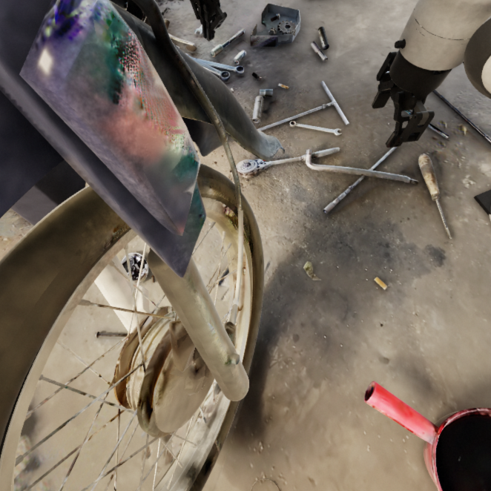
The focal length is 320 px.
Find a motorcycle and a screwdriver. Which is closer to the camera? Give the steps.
Motorcycle: at (50, 13), depth ≈ 12.9 cm
Screwdriver: at (432, 187), depth ≈ 72.9 cm
Compare the depths: 12.9 < 72.9
Closer: motorcycle
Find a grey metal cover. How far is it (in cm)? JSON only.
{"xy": [258, 38], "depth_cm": 95.5}
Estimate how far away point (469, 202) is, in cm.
73.0
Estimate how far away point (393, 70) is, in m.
0.474
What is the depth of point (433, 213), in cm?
72.7
